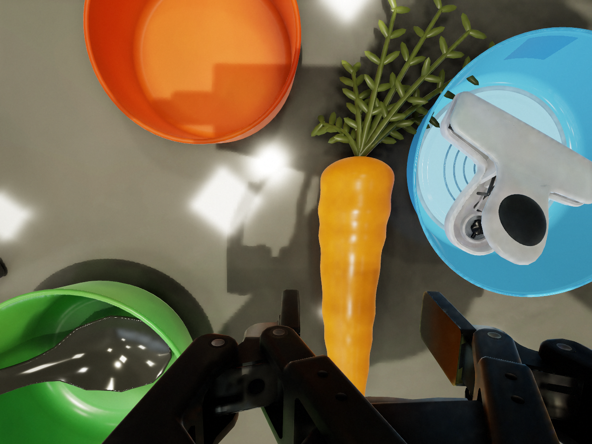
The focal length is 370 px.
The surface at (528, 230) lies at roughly 160 mm from the camera.
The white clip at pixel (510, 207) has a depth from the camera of 162 mm.
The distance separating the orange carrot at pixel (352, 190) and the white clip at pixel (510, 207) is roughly 69 mm.
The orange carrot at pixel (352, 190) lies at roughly 171 mm from the camera.
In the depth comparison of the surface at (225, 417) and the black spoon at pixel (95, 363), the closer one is the surface at (225, 417).
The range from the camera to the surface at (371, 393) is 236 mm.
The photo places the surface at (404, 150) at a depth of 207 mm.
